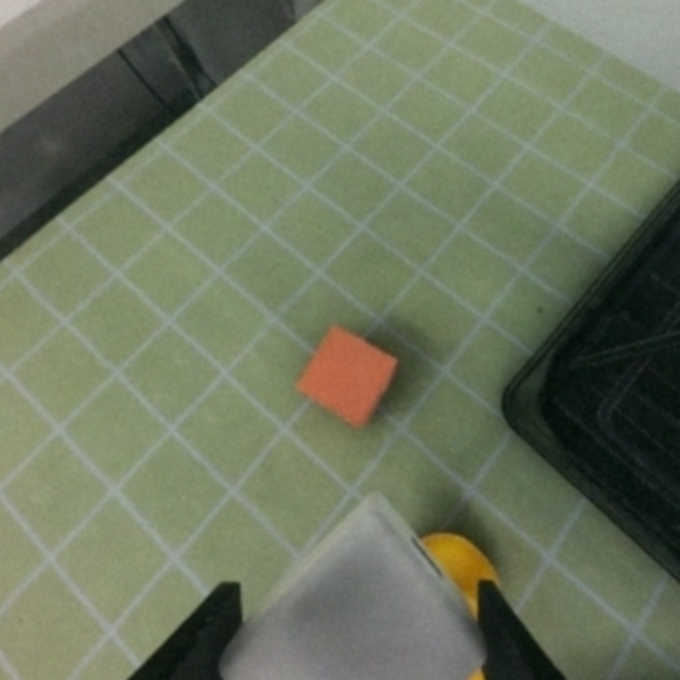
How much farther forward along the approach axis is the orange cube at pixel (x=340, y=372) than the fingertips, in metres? Approx. 0.066 metres
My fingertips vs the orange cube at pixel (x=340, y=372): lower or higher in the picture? Lower
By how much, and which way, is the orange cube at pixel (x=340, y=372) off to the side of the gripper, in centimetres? 1.4 centimetres left
